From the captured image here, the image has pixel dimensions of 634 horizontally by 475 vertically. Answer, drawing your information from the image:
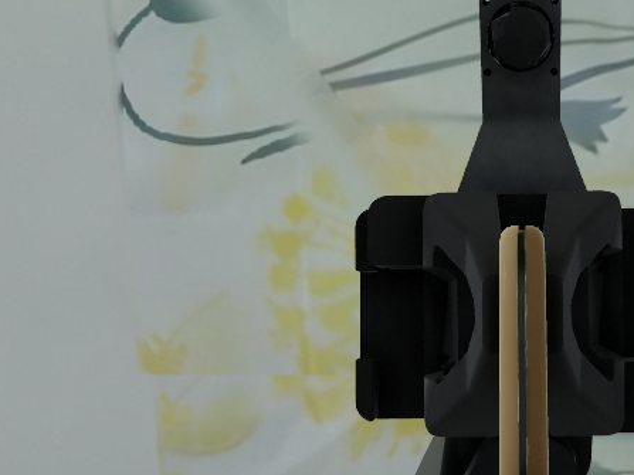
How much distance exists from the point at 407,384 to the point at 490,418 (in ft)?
0.177

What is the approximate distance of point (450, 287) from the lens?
210 mm

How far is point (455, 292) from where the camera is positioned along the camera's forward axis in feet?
0.662

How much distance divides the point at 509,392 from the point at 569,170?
0.125 metres

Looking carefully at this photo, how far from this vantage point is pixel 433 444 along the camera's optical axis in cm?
38.2

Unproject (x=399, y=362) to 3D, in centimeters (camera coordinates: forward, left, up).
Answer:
(23.9, -2.6, -3.9)

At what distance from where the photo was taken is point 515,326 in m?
0.132

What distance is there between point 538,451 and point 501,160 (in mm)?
133

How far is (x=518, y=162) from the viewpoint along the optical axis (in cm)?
24.0

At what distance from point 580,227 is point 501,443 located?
2.46 inches

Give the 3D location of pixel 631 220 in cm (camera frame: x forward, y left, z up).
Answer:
(22.3, -9.7, 0.6)

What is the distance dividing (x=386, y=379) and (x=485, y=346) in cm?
10.3

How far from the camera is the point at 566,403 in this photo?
168mm

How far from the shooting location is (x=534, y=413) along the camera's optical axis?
0.419 feet

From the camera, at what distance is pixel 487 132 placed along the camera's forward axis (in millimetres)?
244

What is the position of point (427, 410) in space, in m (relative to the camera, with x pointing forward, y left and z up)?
(0.205, -0.030, -0.047)

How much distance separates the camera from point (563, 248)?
0.501 ft

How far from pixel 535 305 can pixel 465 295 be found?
67 millimetres
